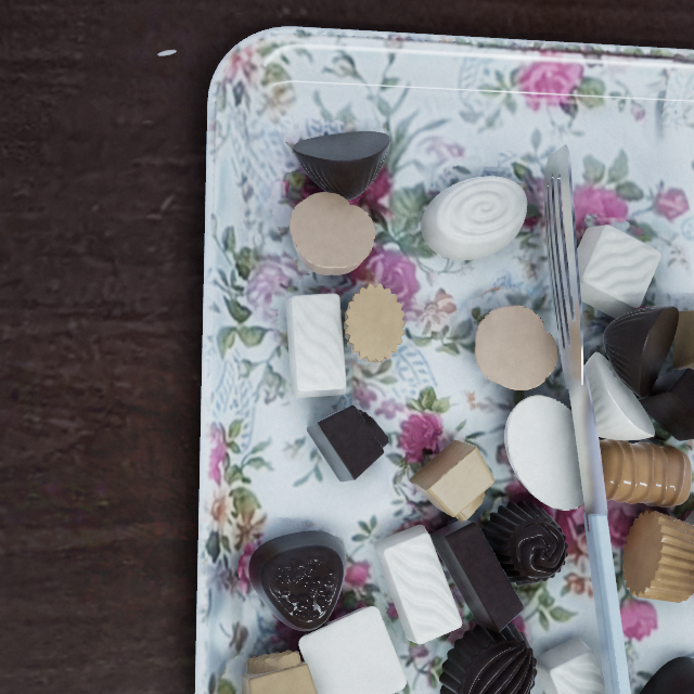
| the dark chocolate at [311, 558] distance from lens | 0.244 m. |
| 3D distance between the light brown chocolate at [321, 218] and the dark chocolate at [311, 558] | 0.112 m. |
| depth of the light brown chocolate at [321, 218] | 0.262 m. |
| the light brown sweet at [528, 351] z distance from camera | 0.262 m. |
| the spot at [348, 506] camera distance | 0.265 m. |
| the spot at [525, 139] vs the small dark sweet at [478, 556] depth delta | 0.040 m. |
